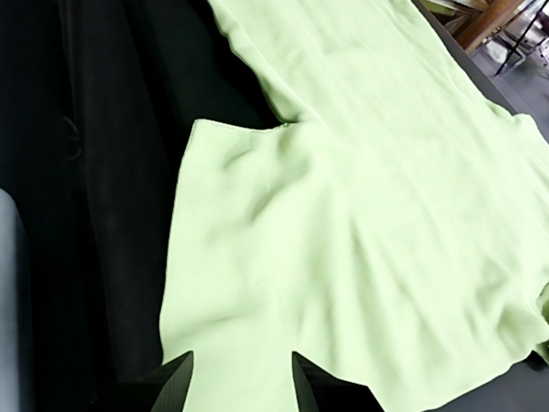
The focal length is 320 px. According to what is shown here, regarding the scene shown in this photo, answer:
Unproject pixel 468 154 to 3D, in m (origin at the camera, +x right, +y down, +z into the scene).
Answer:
(0.206, -0.056, 0.351)

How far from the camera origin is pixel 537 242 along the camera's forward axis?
1.076 ft

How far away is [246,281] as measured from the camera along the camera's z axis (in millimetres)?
166

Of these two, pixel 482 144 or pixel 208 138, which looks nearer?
pixel 208 138

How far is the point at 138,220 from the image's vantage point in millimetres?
321

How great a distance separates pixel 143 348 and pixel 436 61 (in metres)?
0.553

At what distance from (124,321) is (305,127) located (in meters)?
0.456

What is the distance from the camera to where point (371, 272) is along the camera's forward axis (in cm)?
19.6

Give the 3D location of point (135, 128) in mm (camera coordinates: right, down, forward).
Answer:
(-134, -74, 290)

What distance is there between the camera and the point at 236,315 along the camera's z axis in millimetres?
154

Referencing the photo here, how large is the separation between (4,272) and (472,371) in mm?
627

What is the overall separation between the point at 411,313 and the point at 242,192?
12.7 centimetres

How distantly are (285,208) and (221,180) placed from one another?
41mm

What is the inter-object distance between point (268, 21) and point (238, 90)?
0.110 meters

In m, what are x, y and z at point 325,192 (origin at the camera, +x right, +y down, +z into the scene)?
(0.033, -0.009, 0.209)

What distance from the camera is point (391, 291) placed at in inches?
7.98

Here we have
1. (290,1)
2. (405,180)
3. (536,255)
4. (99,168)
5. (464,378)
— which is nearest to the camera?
(464,378)

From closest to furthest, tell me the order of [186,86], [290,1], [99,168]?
1. [186,86]
2. [290,1]
3. [99,168]

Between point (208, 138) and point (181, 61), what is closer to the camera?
point (208, 138)

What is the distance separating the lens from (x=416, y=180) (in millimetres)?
287

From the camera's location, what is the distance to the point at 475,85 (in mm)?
515

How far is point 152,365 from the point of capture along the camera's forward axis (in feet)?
1.150

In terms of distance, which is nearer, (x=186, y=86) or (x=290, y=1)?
(x=186, y=86)
